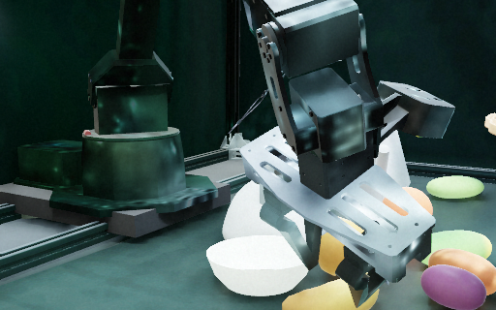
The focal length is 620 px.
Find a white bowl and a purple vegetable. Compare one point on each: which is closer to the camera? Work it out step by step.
White bowl: at (241, 261), depth: about 61.4 cm
Purple vegetable: at (451, 293), depth: about 50.1 cm
Depths: 50.1 < 61.4
Closer to the camera: purple vegetable
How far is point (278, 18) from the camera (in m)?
0.34
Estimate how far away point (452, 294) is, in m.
0.50
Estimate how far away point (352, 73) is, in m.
0.39
